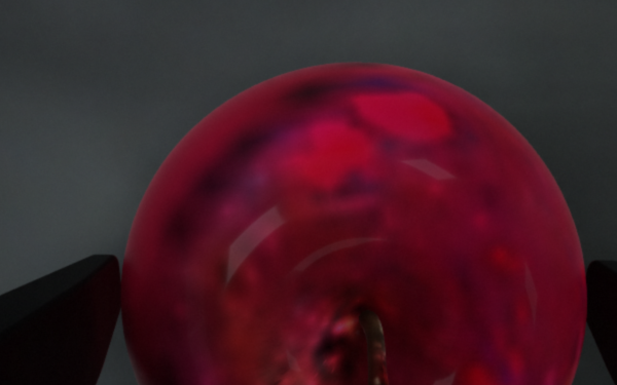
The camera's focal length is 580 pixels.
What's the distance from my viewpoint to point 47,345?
8.1 centimetres
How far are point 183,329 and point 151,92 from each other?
8.0 centimetres
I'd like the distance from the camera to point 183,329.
8.2 centimetres
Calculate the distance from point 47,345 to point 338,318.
4.1 centimetres
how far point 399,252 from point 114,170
9.2 centimetres
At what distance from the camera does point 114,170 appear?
14.7 centimetres
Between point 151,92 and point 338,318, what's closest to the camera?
Point 338,318
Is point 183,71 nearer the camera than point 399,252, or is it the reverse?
Point 399,252
